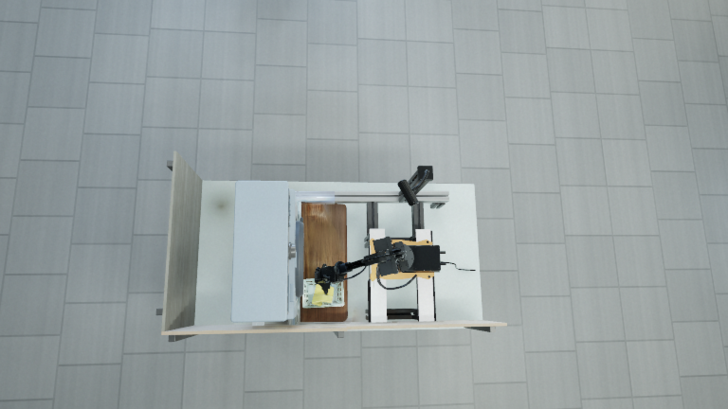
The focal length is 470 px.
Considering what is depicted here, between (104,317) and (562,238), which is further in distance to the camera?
(562,238)

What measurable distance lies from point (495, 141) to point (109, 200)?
2.222 meters

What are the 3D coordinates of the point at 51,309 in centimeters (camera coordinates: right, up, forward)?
(-159.1, -53.3, 240.1)

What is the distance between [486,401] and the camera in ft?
8.368

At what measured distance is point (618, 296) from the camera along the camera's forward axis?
2.754 metres

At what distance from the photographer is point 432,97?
2.875 m

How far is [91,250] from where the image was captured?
8.133 ft

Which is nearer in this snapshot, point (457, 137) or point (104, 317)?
point (104, 317)

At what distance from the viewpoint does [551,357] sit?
2638 mm

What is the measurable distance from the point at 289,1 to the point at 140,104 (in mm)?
1081

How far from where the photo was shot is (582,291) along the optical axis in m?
2.736

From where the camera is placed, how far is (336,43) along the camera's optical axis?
2.876 m

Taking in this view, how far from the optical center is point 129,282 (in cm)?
246.8

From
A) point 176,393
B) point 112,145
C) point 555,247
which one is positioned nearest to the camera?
point 176,393

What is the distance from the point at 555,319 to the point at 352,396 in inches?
48.26

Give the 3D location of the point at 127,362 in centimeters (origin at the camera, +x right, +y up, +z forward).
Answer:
(-120.0, -80.1, 239.1)

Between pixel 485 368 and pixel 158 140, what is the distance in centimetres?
221.0
